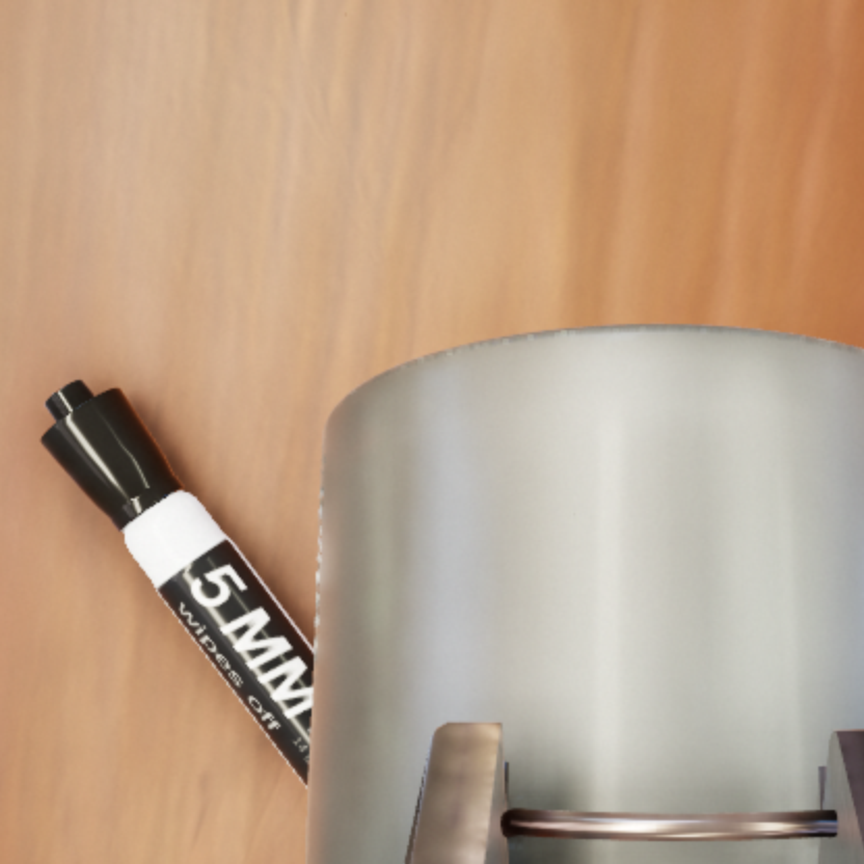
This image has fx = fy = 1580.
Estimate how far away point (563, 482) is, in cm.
17.6
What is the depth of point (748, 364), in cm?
18.0
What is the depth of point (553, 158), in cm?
31.4
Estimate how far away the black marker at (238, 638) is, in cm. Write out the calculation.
Actual size ≈ 1.7 cm
Edges: (209, 660), (282, 606)
Size in the image = √((282 - 209)² + (660 - 606)²) = 91 px
Distance from the camera = focal length · actual size / size in the image = 1580 · 1.7 / 91 = 29.5 cm
